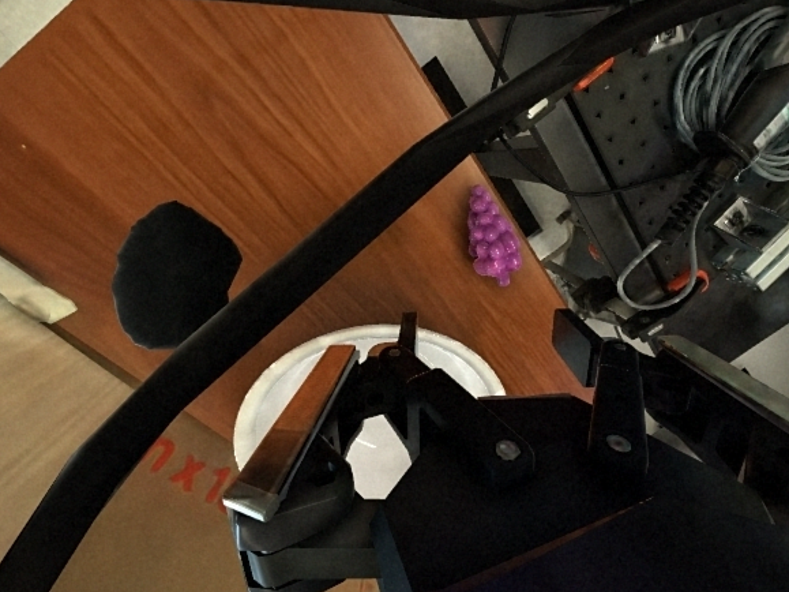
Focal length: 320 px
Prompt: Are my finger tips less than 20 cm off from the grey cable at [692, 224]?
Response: No.

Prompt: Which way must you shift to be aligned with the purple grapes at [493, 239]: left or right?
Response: Confirmed: right.

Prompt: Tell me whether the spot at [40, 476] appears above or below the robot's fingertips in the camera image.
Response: The spot at [40, 476] appears below the robot's fingertips in the camera image.

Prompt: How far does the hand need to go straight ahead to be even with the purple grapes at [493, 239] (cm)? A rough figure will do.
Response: Around 8 cm forward.

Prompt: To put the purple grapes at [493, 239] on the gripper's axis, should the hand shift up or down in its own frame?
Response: Shift up.

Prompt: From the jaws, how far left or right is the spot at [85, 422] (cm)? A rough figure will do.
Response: From here, 29 cm left.

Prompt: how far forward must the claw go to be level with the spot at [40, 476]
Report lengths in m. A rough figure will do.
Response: Roughly 0.02 m ahead of the tips.

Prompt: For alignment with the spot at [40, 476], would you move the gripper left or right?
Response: Going by the photo, left.

